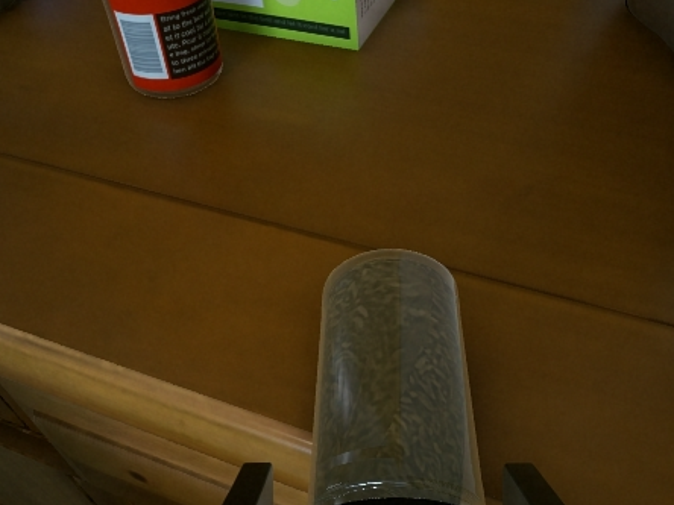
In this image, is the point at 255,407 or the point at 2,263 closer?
the point at 255,407

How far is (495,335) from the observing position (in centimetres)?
20.6

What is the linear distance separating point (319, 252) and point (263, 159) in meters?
0.067

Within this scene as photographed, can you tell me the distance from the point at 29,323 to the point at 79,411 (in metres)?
0.133

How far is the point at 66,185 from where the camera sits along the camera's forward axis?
0.903 feet

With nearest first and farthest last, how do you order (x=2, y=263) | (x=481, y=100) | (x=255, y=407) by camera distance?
(x=255, y=407)
(x=2, y=263)
(x=481, y=100)

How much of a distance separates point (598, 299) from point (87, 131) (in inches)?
9.87

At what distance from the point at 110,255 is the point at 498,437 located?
0.535 feet

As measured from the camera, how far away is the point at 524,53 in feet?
1.118

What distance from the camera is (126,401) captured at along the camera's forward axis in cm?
20.6

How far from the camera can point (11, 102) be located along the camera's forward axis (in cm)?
32.7

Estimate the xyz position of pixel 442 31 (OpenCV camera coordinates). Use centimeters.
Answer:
(6.4, -13.5, 36.4)

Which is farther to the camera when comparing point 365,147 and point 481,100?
point 481,100

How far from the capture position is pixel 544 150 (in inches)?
10.93

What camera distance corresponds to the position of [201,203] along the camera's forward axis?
0.262m

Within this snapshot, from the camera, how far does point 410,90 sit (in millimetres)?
319

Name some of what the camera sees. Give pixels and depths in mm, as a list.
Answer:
- red-lidded spice bottle [163,46]: 301 mm

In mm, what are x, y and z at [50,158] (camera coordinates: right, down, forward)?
(-136, -45, 290)
